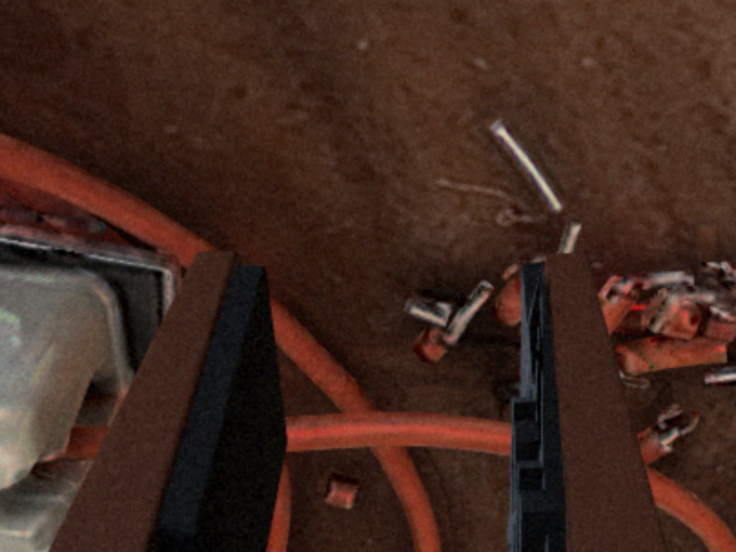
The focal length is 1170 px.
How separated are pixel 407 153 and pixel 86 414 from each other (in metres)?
0.094

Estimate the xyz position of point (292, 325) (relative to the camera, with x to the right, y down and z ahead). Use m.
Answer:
(-0.018, 0.012, 0.285)

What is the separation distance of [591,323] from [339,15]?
0.468 feet

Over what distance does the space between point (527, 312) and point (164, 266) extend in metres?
0.156

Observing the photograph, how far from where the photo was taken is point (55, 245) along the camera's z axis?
0.851ft

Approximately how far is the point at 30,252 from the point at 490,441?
0.361 feet

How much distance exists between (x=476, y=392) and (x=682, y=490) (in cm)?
5.7

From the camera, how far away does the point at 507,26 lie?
9.08 inches

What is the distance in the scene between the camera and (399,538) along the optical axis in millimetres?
346

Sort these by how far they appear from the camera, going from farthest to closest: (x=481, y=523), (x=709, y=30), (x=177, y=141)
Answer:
1. (x=481, y=523)
2. (x=177, y=141)
3. (x=709, y=30)

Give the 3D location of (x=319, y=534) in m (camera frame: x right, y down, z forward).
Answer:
(-0.014, 0.077, 0.352)

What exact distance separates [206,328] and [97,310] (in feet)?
0.501

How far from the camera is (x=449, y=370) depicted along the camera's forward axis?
0.975 feet

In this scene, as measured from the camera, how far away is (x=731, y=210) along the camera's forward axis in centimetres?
24.9

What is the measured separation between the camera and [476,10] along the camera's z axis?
0.754 feet

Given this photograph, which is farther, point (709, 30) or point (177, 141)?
point (177, 141)

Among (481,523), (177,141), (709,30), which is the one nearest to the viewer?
(709,30)

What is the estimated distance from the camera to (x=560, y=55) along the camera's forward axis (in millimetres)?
233

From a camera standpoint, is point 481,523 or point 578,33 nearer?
point 578,33

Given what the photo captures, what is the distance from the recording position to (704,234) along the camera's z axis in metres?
0.254

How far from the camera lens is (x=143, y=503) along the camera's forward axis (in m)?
0.094

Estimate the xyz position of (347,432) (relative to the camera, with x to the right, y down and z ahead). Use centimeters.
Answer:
(-0.4, 3.4, 25.7)
